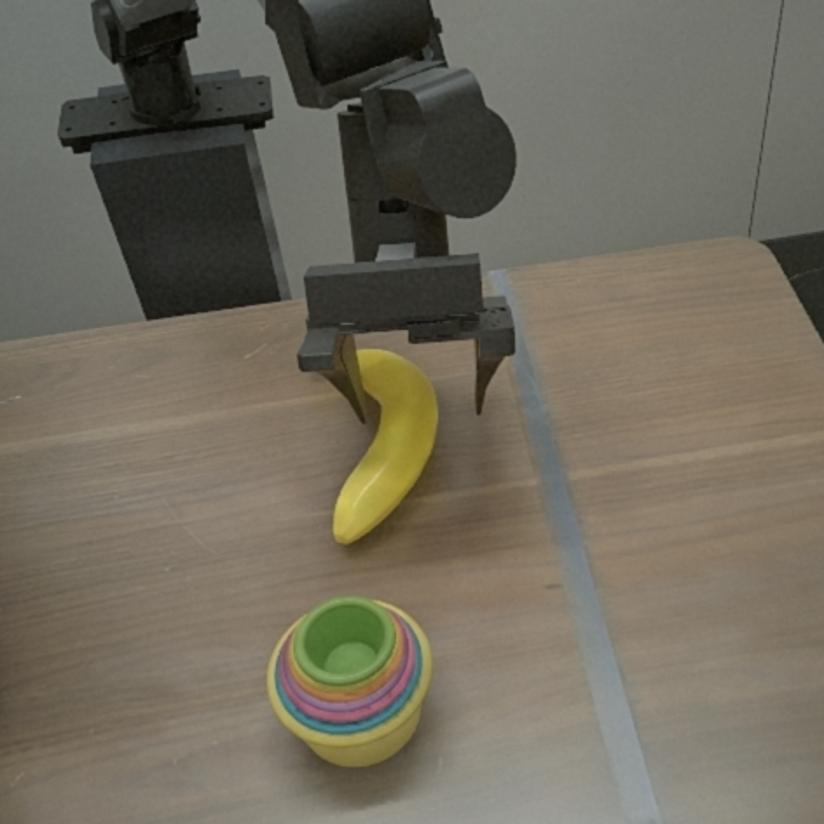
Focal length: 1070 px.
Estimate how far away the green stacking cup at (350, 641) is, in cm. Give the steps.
Physical span ≈ 5.1 cm
Endpoints: (293, 641), (395, 641)
Span in pixels = 395 - 293 = 102 px
Distance from the camera = focal length * physical span / span in pixels = 1070 * 5.1 / 102 = 53.5 cm
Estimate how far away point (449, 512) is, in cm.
68.3
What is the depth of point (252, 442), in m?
0.731
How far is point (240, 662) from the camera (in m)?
0.615
